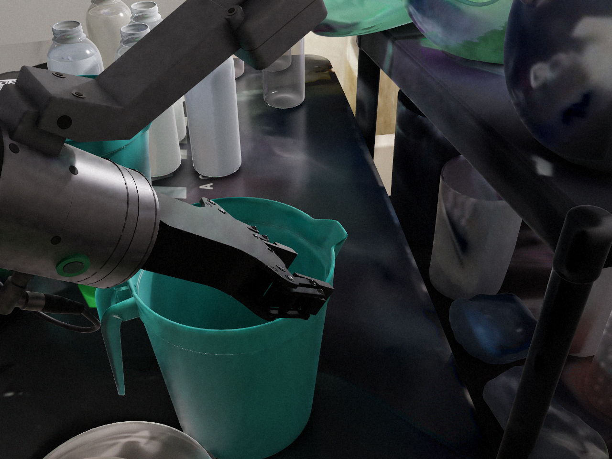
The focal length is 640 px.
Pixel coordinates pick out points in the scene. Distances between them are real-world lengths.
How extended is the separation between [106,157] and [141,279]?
0.20m

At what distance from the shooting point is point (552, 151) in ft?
2.02

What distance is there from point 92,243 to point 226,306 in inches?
13.39

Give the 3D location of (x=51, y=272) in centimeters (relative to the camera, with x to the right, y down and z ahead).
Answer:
(-10.5, 1.8, 26.3)

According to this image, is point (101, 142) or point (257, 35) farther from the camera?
point (101, 142)

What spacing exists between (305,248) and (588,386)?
497 millimetres

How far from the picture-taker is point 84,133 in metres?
0.25

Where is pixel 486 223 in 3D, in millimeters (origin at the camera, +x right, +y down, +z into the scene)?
(244, -9, 864)

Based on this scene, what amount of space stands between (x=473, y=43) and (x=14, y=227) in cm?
64.6

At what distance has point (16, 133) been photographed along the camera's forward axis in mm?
233

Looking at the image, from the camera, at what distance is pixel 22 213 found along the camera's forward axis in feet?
0.77

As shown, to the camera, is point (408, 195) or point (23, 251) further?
point (408, 195)

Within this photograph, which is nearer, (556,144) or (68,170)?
(68,170)

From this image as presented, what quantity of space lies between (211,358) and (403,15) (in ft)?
1.93

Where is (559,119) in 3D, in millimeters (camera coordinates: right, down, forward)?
(222, -96, 558)

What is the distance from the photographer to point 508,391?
2.585ft

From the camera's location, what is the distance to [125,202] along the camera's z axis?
0.27 meters

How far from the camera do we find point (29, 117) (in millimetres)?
233

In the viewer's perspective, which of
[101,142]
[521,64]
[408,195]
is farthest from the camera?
[408,195]

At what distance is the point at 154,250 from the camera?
294 mm

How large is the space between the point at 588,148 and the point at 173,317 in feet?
1.29

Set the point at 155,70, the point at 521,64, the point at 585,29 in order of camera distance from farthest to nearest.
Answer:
the point at 521,64
the point at 585,29
the point at 155,70

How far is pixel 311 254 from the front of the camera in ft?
1.73
